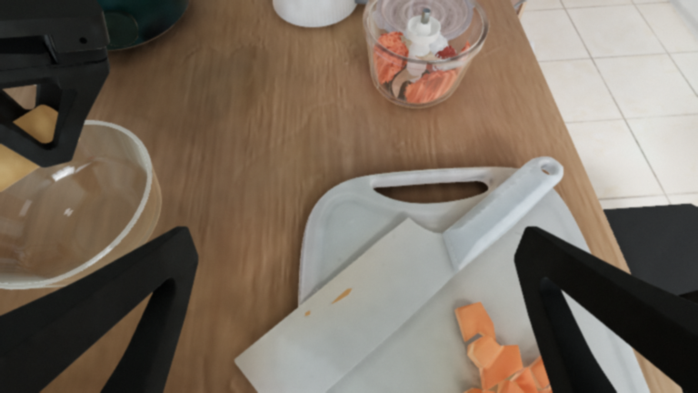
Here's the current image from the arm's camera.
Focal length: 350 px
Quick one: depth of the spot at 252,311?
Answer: approx. 25.1 centimetres
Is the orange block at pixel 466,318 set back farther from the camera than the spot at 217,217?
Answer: no
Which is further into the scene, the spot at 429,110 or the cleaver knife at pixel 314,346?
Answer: the spot at 429,110
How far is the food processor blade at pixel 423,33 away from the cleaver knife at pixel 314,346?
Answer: approx. 25.3 centimetres
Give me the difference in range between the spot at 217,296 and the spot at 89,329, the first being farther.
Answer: approx. 19.0 centimetres
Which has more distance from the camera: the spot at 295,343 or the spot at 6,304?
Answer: the spot at 6,304
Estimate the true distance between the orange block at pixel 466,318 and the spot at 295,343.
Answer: approx. 10.8 centimetres
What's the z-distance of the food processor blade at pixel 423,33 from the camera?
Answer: approx. 29.3 centimetres
